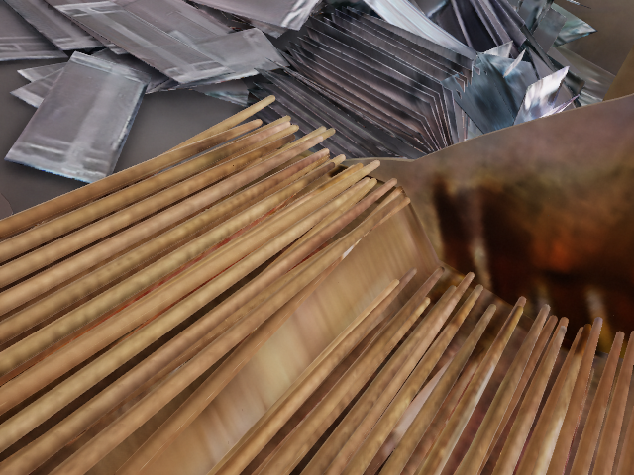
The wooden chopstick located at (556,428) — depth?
209 millimeters.
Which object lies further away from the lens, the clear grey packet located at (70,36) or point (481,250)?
The clear grey packet located at (70,36).
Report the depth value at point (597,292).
268 millimeters.
